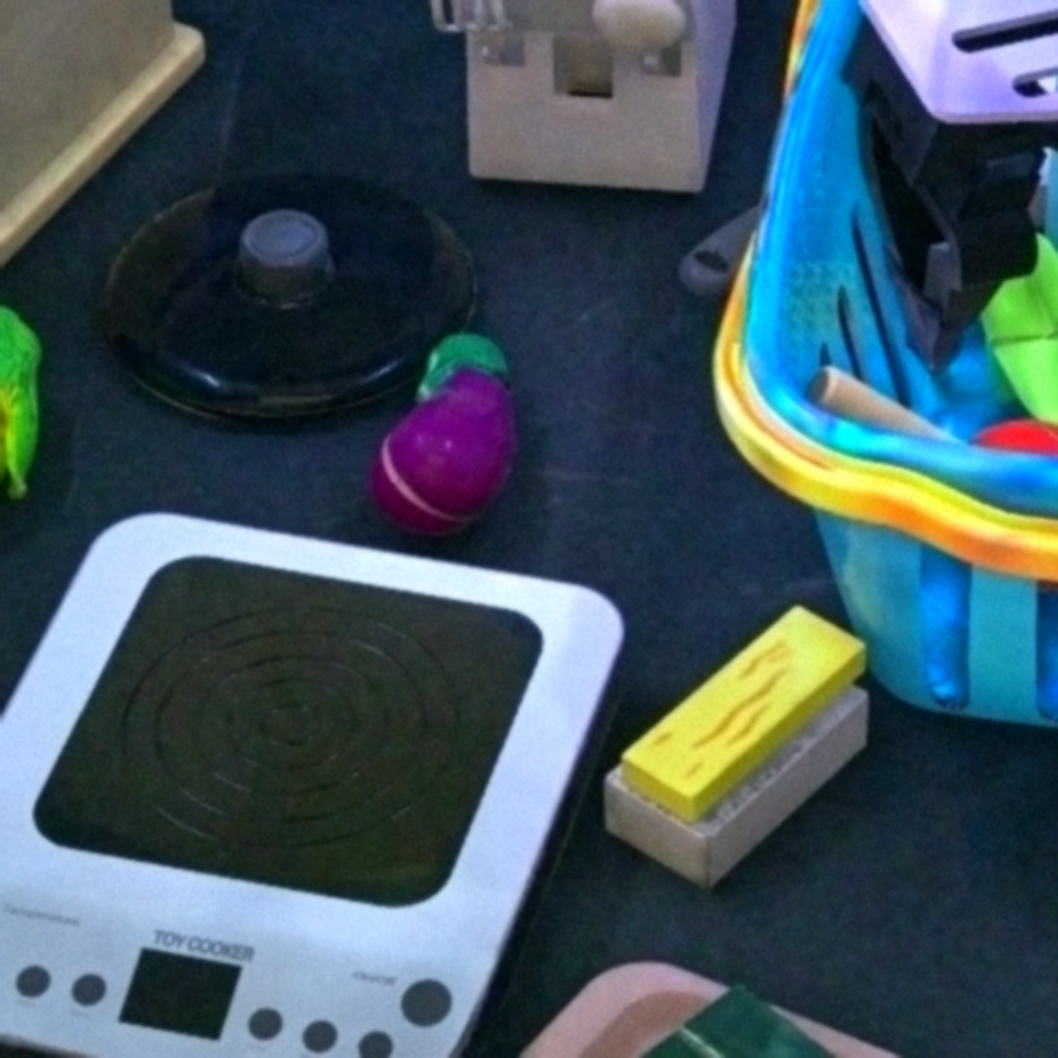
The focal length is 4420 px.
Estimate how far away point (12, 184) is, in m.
1.382
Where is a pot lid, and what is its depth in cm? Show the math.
Location: (239, 267)
Edge pixels: (101, 299), (478, 299)
Size in the image = 478 - 101 = 377 px
Actual size ~ 11.5 cm
Depth = focal length * actual size / size in the image = 4420 * 11.5 / 377 = 134.8 cm
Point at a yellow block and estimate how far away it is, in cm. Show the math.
Location: (715, 752)
Edge pixels: (712, 676), (775, 749)
Size in the image = sqrt((775 - 712)**2 + (749 - 676)**2) = 96 px
Actual size ~ 2.7 cm
Depth = focal length * actual size / size in the image = 4420 * 2.7 / 96 = 124.3 cm
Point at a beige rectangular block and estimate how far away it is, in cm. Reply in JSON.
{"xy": [754, 812], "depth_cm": 119.4}
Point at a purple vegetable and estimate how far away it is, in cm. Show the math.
Location: (452, 437)
Edge pixels: (422, 403), (514, 453)
Size in the image = sqrt((514 - 422)**2 + (453 - 403)**2) = 105 px
Actual size ~ 3.1 cm
Depth = focal length * actual size / size in the image = 4420 * 3.1 / 105 = 130.5 cm
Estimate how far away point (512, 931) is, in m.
1.140
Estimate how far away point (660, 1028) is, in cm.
115.2
